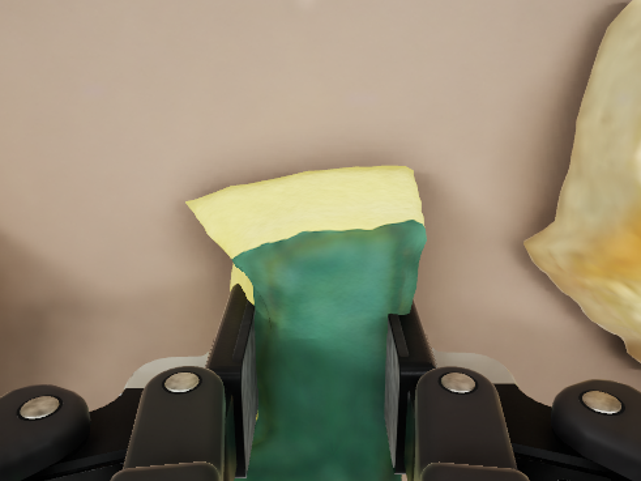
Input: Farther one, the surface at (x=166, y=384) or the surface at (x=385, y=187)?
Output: surface at (x=385, y=187)
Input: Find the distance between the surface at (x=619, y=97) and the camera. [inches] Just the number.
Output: 4.4
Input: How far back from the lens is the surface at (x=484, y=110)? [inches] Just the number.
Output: 5.1
